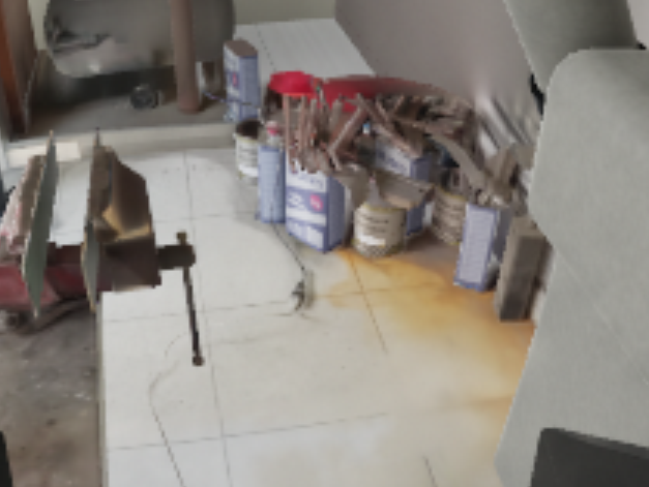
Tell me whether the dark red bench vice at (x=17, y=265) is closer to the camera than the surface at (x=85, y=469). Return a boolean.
False

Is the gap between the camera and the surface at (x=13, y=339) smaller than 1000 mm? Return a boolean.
True

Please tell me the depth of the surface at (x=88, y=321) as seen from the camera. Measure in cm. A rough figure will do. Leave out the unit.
65

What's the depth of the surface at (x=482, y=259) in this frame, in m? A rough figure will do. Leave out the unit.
2.04

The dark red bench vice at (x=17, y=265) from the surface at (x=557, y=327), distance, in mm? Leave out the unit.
455

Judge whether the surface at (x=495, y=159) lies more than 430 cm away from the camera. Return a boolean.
False

